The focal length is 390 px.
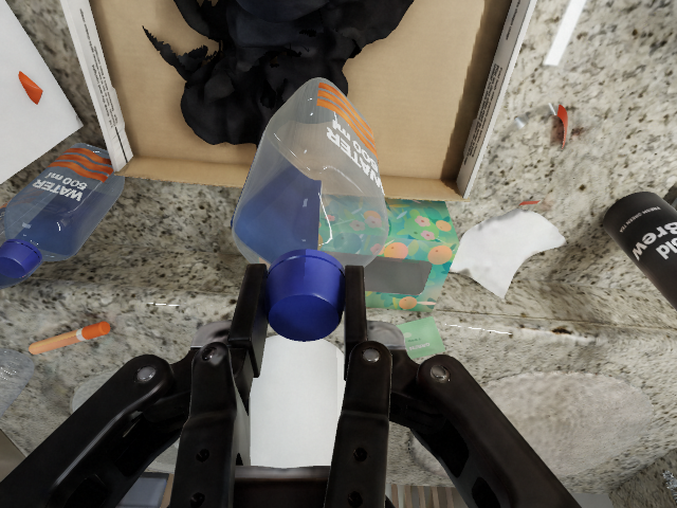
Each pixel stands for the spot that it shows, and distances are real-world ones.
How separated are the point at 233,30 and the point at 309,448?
15.30 inches

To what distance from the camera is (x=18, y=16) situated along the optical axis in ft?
1.23

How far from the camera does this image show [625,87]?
41.3 cm

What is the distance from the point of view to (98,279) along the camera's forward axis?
494mm

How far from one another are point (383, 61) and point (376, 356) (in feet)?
1.19

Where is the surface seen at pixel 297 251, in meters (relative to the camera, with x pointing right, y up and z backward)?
(-0.015, 0.001, -0.144)

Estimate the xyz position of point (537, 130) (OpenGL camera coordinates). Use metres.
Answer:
(0.228, 0.141, -0.443)

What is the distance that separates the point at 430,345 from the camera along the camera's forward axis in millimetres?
503

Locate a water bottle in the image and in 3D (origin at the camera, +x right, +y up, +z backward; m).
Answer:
(71, 204), at (-0.259, 0.048, -0.376)

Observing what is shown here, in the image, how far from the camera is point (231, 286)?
51.2cm

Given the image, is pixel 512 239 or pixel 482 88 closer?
pixel 482 88

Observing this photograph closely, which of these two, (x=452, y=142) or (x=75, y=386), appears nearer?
(x=452, y=142)

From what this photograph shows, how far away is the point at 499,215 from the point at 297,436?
370 millimetres

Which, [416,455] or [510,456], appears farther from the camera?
[416,455]

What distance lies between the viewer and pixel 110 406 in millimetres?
97

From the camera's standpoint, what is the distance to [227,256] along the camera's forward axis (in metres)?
0.56

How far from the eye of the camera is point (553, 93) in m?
0.42

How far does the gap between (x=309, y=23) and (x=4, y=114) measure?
288mm
